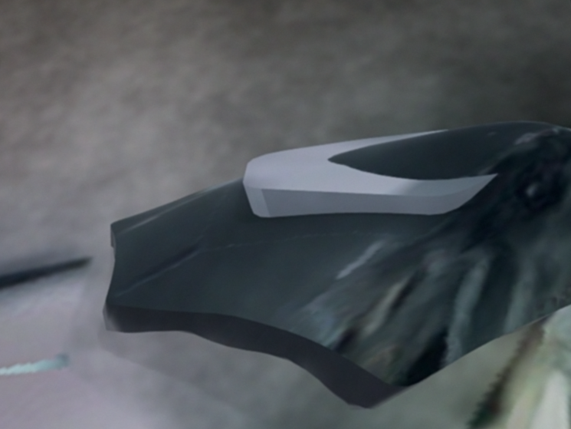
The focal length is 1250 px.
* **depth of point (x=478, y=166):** 57.1 centimeters
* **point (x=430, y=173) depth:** 58.3 centimeters
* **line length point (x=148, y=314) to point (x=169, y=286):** 2.0 centimeters
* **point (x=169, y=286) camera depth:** 64.1 centimeters
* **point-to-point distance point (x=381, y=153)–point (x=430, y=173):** 4.0 centimeters
